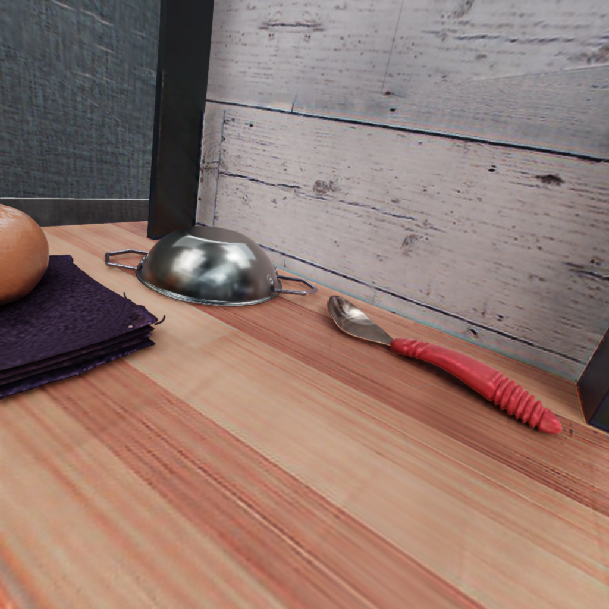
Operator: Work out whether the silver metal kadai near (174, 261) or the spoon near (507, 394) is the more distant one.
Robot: the silver metal kadai
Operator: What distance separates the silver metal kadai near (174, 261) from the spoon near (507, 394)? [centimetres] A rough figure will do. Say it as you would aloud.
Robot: nineteen centimetres
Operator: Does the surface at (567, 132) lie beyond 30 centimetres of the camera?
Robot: nope
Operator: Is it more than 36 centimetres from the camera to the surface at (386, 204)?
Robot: nope
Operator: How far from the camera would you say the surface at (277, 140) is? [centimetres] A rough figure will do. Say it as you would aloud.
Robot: twenty-eight centimetres
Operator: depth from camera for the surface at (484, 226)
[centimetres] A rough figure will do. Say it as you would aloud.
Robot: twenty-two centimetres
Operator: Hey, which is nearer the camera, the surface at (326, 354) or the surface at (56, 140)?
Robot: the surface at (326, 354)
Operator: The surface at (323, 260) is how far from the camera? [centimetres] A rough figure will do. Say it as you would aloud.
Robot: twenty-nine centimetres
